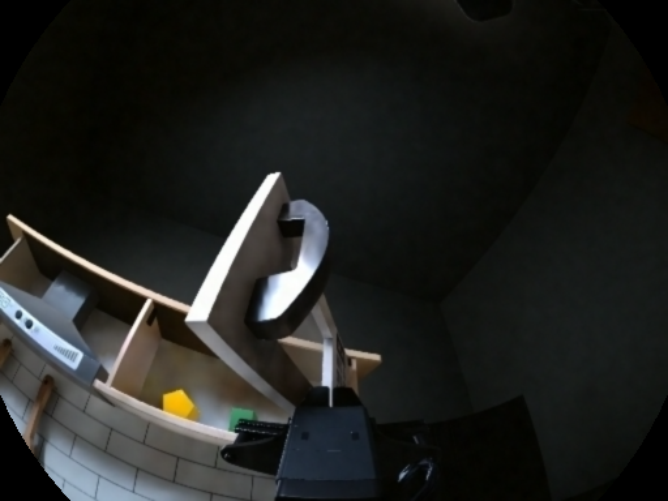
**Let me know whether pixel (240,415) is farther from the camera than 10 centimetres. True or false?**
True.

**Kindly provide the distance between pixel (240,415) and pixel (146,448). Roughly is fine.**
15 centimetres.

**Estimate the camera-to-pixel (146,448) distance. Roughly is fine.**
18 centimetres.

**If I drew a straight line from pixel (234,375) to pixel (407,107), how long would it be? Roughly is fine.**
193 centimetres.

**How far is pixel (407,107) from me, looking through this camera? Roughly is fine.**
161 centimetres.

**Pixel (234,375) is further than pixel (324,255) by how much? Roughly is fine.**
22 centimetres.

